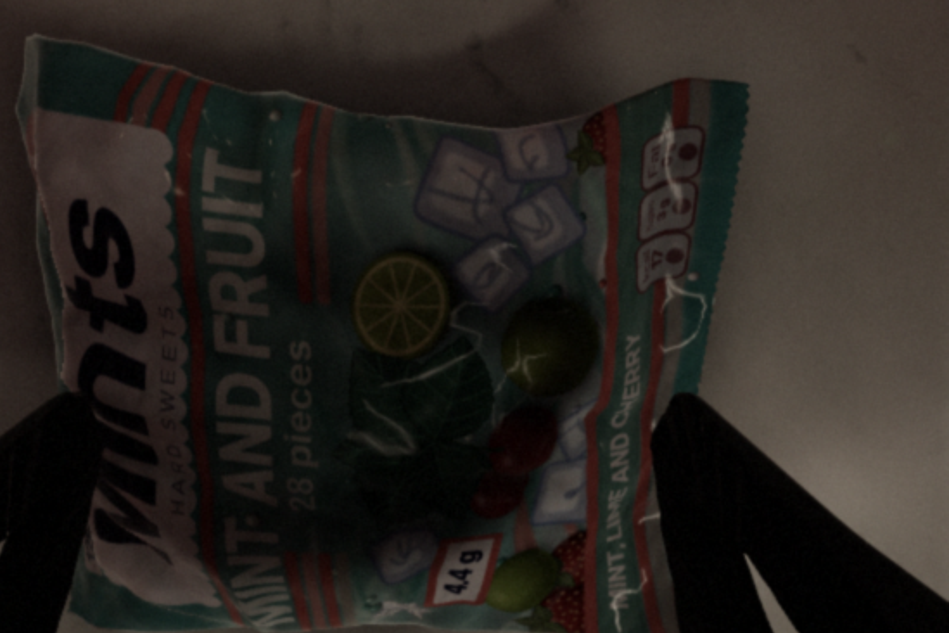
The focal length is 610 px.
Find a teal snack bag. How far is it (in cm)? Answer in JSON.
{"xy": [500, 291], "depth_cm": 11.0}
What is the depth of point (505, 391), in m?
0.12
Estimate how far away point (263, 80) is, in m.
0.15
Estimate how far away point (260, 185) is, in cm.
10.5
